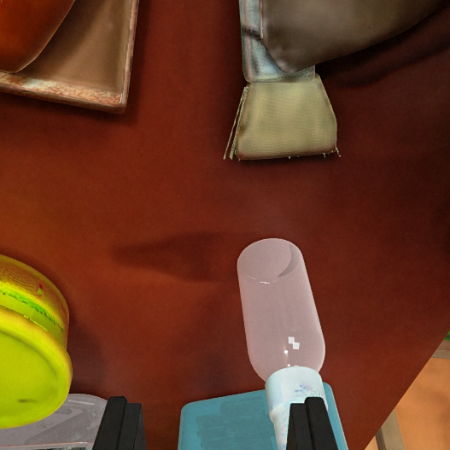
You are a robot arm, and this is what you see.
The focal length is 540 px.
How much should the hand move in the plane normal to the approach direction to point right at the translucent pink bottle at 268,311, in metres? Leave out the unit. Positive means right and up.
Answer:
(0.020, -0.036)
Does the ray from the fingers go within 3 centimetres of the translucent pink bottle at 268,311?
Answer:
no
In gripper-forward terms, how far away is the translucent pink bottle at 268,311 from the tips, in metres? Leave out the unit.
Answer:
0.088
